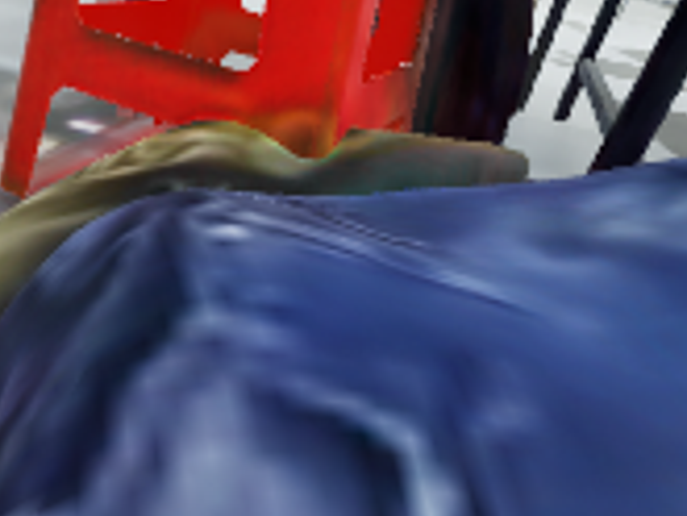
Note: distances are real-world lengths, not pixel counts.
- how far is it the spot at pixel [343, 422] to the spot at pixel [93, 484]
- About 3.1 inches.
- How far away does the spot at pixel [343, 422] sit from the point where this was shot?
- About 7.7 inches.
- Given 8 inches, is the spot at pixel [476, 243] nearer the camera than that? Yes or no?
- No.
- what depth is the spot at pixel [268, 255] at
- About 10.1 inches.
